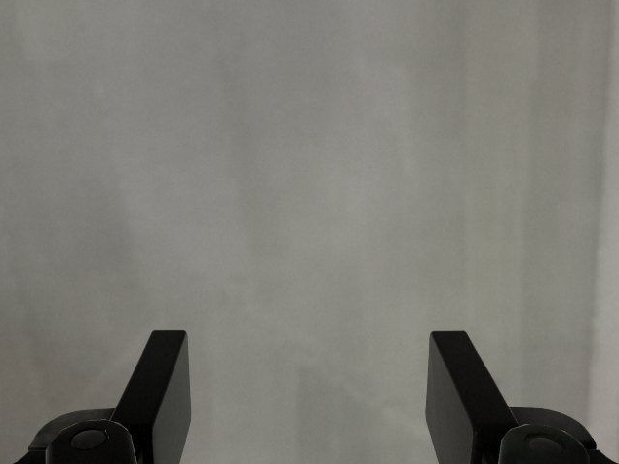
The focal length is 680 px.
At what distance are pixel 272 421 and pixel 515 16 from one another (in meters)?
0.179

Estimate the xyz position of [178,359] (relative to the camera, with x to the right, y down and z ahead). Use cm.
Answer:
(-2.4, 2.4, 12.7)

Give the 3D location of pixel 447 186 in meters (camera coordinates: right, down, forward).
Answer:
(0.049, -0.016, 0.240)

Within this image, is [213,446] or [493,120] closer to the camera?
[493,120]

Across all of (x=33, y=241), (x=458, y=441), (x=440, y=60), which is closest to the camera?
(x=458, y=441)

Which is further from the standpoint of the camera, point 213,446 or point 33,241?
point 213,446

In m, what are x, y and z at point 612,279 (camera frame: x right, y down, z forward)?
(0.107, 0.017, 0.243)

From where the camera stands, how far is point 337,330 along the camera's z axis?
266 millimetres

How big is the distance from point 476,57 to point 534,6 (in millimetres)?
23

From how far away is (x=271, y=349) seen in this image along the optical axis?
0.886 feet

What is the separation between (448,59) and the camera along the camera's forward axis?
22.3 cm

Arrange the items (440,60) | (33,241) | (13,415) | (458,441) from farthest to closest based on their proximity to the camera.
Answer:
(13,415) → (33,241) → (440,60) → (458,441)

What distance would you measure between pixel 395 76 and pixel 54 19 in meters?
0.114

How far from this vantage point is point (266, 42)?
0.224 meters

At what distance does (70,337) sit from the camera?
26.6 centimetres

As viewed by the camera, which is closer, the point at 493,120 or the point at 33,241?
the point at 493,120

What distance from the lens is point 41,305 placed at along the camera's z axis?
0.853ft

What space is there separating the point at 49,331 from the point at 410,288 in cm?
14.1

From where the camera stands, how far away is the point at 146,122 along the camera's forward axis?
23.6 cm

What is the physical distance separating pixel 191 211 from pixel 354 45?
0.083 m

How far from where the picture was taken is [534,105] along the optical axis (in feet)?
0.739

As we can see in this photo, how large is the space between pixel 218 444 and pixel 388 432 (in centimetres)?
7.1

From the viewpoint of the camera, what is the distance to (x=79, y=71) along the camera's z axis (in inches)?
8.99
